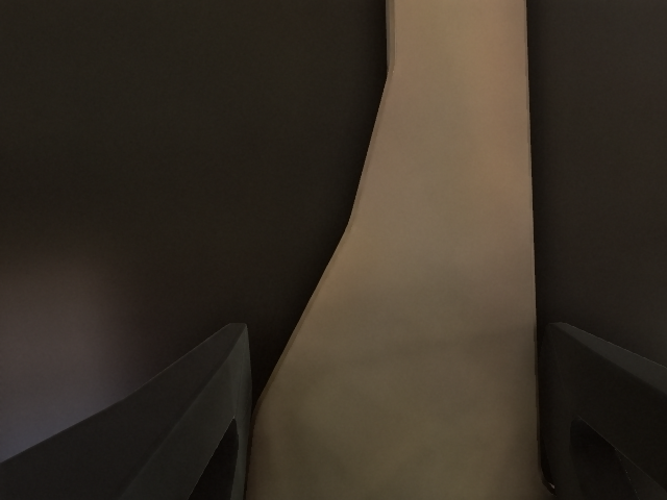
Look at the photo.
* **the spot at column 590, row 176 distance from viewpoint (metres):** 0.12
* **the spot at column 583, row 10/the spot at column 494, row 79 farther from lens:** spot at column 583, row 10
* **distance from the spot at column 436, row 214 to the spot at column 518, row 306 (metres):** 0.02
